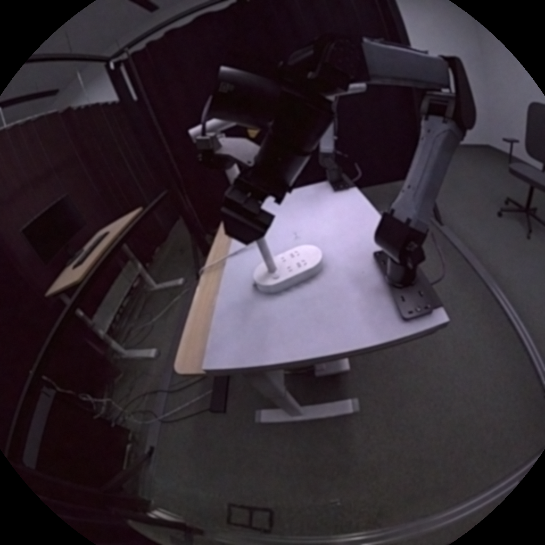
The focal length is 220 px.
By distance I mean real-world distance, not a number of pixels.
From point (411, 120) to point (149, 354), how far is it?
8.382 ft

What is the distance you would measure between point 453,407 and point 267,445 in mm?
814

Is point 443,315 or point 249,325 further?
point 249,325

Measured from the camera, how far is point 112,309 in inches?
54.52

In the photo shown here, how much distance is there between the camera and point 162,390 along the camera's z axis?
1.059m

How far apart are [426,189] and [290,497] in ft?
3.465

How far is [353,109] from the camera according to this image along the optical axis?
4.036 ft

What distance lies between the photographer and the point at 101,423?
28.51 inches

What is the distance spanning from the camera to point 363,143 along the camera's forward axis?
4.603ft

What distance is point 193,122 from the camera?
4.311ft

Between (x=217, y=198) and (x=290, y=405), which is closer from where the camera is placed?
(x=290, y=405)

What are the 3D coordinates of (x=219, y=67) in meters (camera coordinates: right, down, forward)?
(-0.357, -1.380, 1.031)

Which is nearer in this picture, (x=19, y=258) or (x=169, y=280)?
(x=19, y=258)

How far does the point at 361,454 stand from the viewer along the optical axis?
617 mm

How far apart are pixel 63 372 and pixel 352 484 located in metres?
1.539

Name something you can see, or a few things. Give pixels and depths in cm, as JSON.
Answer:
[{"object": "white desk lamp", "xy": [301, 269], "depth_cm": 50.6}]

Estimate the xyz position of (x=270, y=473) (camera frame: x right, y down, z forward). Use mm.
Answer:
(-10, 822, 652)

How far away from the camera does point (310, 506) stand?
503mm
